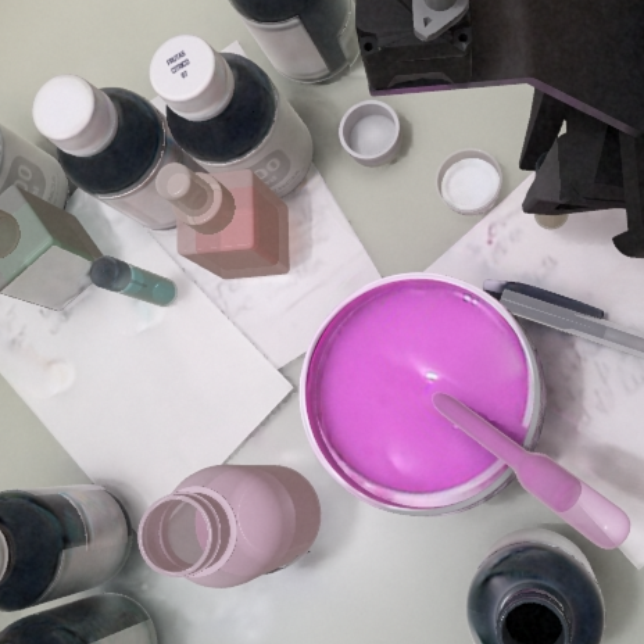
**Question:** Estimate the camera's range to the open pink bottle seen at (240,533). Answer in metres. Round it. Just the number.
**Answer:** 0.30

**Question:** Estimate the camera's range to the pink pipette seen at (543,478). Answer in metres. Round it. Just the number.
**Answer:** 0.27

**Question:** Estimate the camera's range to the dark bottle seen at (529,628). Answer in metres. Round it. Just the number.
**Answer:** 0.35

